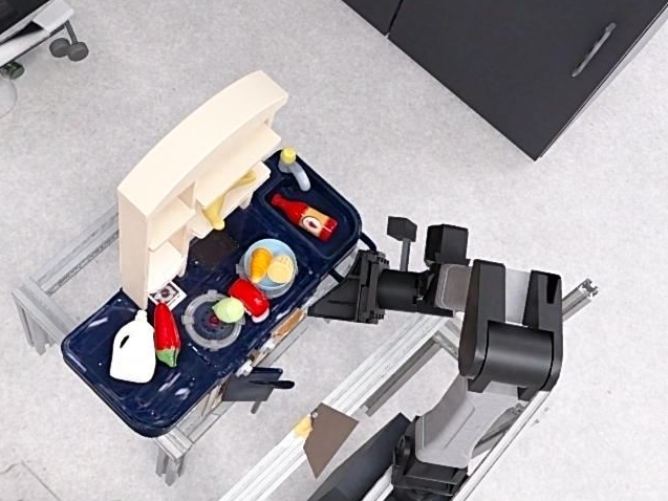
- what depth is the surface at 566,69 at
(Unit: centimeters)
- That's 181 centimeters.
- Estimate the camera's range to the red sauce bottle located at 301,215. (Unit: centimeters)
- Approximately 137 centimeters.
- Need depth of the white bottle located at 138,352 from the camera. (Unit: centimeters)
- I'd estimate 122 centimeters.
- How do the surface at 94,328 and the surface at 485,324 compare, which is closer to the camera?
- Going with the surface at 485,324.
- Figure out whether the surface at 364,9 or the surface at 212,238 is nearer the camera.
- The surface at 212,238, by the look of it.
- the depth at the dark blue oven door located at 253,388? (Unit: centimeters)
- Depth: 140 centimeters.
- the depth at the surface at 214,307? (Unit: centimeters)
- The camera is 128 centimeters from the surface at 214,307.
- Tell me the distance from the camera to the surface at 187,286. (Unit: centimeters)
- About 130 centimeters from the camera.
